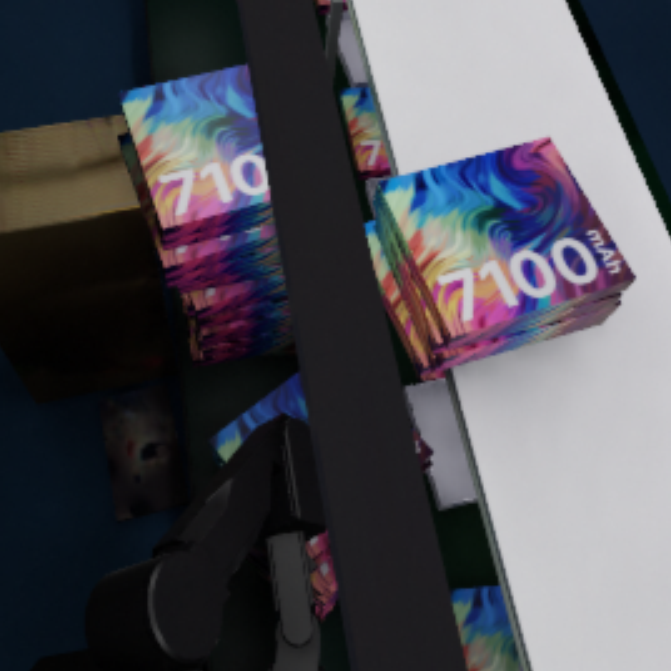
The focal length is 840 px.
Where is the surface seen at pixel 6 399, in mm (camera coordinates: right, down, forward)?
(-960, 182, 2467)

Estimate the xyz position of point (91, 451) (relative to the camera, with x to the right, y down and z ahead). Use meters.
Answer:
(-0.696, 0.326, 2.426)

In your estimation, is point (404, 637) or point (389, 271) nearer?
point (404, 637)

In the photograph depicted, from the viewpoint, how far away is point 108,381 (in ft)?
8.06

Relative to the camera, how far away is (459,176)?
1.21 meters

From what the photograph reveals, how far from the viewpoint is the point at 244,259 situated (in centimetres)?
129.0

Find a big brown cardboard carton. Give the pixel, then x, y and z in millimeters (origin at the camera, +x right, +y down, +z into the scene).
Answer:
[8, 204], at (-667, -270, 1687)

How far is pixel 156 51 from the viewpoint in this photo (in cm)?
212.2

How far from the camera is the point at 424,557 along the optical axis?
423 mm

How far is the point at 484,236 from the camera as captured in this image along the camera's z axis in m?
1.17

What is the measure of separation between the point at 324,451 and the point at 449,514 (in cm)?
131.4

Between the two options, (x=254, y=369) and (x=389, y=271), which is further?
(x=254, y=369)

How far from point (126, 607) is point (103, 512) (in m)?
1.49

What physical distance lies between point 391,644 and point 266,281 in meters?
1.03

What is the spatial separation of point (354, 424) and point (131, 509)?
2.03m

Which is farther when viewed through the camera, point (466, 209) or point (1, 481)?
point (1, 481)

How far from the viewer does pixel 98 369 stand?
236.2cm

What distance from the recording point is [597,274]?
3.799 ft
